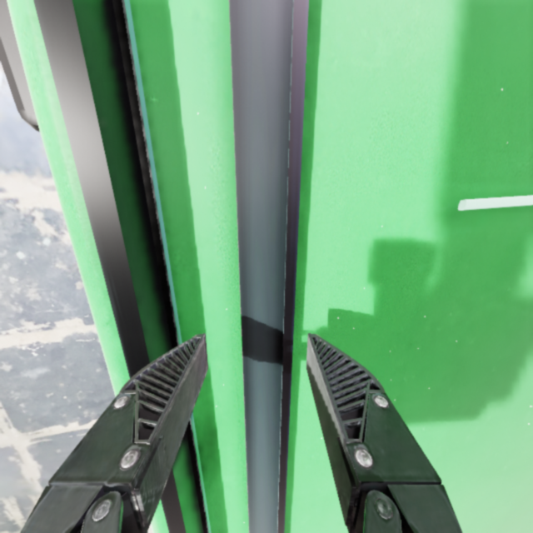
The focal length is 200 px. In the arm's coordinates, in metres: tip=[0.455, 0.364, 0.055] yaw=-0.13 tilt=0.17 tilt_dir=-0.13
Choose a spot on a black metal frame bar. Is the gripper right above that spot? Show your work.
Black metal frame bar: pixel (267, 220)
Spot straight below the gripper: (258, 315)
Offset right in the picture ≈ 0.007 m
Offset up in the picture ≈ 0.078 m
Picture right, in the arm's axes = (cos(yaw), sin(yaw)) = (cos(-0.13), sin(-0.13)) = (0.992, -0.130)
Picture up, in the arm's axes = (-sin(yaw), cos(yaw)) = (0.130, 0.992)
Move = offset right × picture right + offset up × picture up = 0.007 × (0.992, -0.130) + 0.078 × (0.130, 0.992) = (0.017, 0.076) m
Goal = tip + move = (0.455, 0.364) + (0.017, 0.076) = (0.472, 0.440) m
Distance to move = √(0.017² + 0.076²) = 0.078 m
Lined up (within 0.02 m)? 0.078 ≥ 0.02, so no
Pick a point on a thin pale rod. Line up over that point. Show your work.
Thin pale rod: pixel (477, 205)
Spot straight below the gripper: (258, 315)
Offset right in the picture ≈ 0.198 m
Offset up in the picture ≈ 0.089 m
Picture right, in the arm's axes = (cos(yaw), sin(yaw)) = (cos(-0.13), sin(-0.13)) = (0.992, -0.130)
Picture up, in the arm's axes = (-sin(yaw), cos(yaw)) = (0.130, 0.992)
Move = offset right × picture right + offset up × picture up = 0.198 × (0.992, -0.130) + 0.089 × (0.130, 0.992) = (0.208, 0.063) m
Goal = tip + move = (0.455, 0.364) + (0.208, 0.063) = (0.663, 0.427) m
Distance to move = √(0.208² + 0.063²) = 0.217 m
Lined up before the move (within 0.02 m)? 0.217 ≥ 0.02, so no
